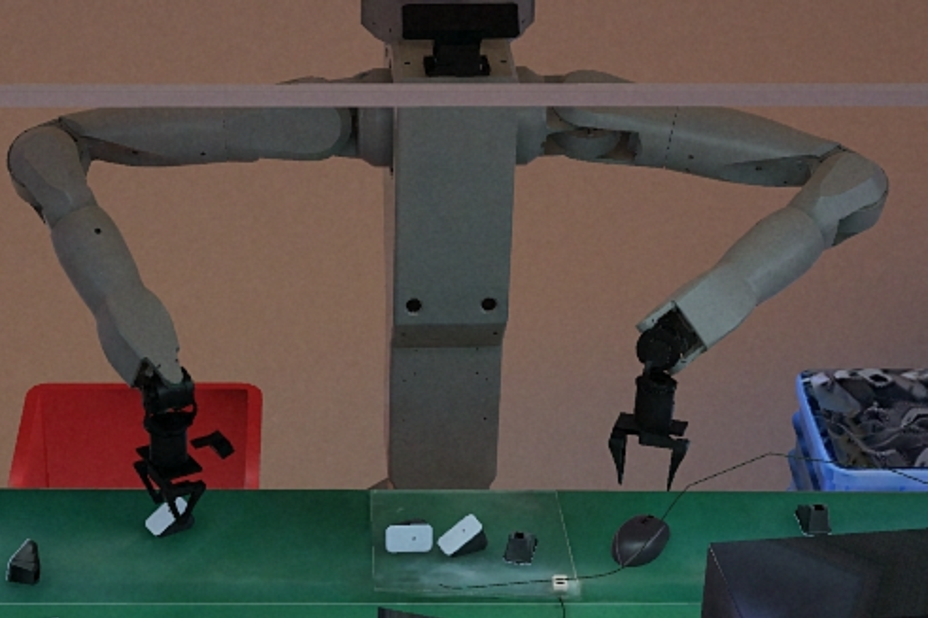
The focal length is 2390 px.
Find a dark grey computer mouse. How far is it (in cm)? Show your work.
Pixel: (632, 535)
Endpoints: (622, 523), (655, 557)
Size in pixels = √((655 − 622)² + (557 − 523)²) = 47 px
True size ≈ 7.3 cm
Depth = focal length × true size / size in pixels = 2390 × 7.3 / 47 = 371.2 cm
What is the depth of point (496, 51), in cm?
368.6
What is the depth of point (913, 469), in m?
3.991
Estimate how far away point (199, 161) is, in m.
3.758
